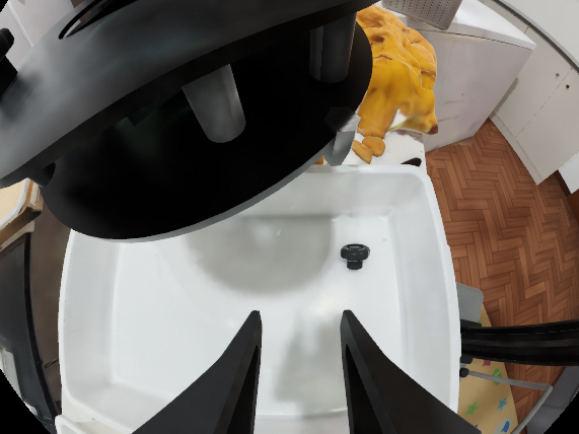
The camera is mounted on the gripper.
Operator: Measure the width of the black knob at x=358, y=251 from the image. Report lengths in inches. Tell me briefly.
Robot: Around 1.3 inches, I'd say.
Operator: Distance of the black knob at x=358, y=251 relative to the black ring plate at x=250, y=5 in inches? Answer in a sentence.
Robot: It's about 10.1 inches.
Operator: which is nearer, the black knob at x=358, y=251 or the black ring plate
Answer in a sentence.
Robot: The nearer one is the black ring plate.
